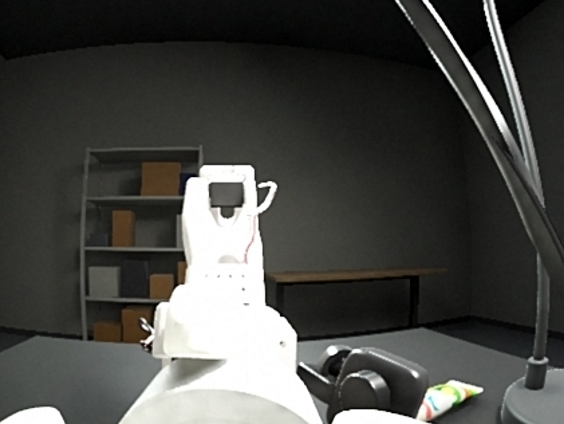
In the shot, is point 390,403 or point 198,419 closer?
point 198,419

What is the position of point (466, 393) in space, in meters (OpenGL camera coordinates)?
(0.186, -0.174, -0.265)

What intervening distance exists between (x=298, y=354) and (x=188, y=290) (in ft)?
1.556

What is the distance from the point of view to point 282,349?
147 mm

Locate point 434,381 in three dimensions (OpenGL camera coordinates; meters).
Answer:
(0.188, -0.200, -0.343)

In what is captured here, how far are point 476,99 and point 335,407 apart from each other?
138 millimetres

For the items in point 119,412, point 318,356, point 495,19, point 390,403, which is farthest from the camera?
point 318,356

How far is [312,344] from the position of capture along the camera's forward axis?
553 millimetres

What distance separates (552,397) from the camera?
20.1cm

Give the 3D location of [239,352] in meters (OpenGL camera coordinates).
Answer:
(-0.008, -0.029, -0.065)

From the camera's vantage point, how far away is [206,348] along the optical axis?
4.6 cm

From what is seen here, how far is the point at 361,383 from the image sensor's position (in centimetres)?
11.8

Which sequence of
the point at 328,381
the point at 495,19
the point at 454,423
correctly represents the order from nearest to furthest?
the point at 328,381 < the point at 454,423 < the point at 495,19

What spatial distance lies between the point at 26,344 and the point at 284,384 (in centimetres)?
58.2

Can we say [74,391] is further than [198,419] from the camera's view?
Yes

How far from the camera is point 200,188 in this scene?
0.281 metres

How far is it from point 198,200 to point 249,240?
6.0cm

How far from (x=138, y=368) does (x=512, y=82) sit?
0.572 m

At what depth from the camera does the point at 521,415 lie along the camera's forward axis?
7.50 inches

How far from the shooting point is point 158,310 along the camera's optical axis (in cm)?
10.5

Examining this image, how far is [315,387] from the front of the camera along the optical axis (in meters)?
0.144

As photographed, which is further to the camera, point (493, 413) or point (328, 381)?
point (493, 413)

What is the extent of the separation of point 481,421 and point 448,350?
23.9 cm
